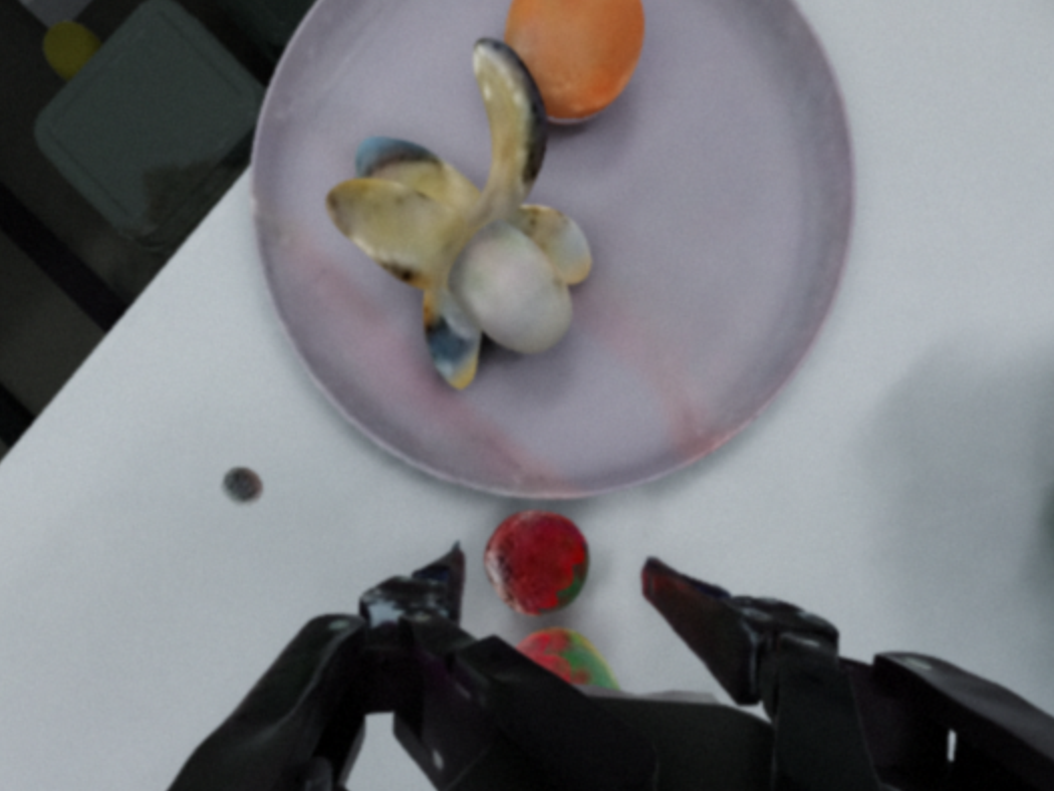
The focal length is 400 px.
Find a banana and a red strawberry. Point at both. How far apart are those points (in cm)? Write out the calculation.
Banana: at (464, 249), depth ≈ 15.5 cm
Red strawberry: at (524, 579), depth ≈ 16.6 cm
Gap in the image plane ≈ 13.4 cm
Depth gap = 16.6 - 15.5 = 1.1 cm
Distance = √(gap in the image plane² + depth gap²) = √(13.4² + 1.1²) = 13.4 cm
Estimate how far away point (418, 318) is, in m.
0.194
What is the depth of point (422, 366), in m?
0.195
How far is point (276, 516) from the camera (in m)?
0.205
